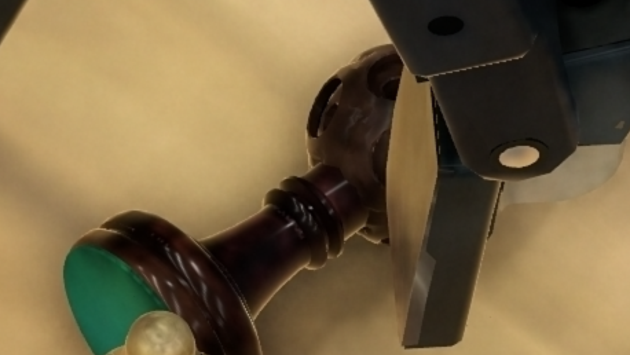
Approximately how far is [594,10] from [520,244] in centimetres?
14.9

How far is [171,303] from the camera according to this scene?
46.5 cm

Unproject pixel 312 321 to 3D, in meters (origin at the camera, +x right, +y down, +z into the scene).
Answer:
(0.000, 0.019, 0.499)

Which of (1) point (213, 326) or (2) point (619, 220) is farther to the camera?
(2) point (619, 220)

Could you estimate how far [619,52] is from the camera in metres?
0.357

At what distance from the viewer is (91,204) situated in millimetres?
506

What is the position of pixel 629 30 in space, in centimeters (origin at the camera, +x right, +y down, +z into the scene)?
(2.9, -1.4, 35.7)

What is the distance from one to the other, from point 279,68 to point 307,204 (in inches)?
1.52

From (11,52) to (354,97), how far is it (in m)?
0.056

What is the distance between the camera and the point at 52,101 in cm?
51.4

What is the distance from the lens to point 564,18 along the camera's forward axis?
1.181 feet

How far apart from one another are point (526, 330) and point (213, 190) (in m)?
0.046

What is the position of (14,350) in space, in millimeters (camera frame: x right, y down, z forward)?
(-39, 22, 494)

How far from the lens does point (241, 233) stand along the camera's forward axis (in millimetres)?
481

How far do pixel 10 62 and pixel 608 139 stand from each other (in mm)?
163

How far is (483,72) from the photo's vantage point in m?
0.347

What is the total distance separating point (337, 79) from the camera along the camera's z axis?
1.619 ft

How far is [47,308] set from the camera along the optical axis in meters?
0.498

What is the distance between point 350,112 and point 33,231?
48 mm
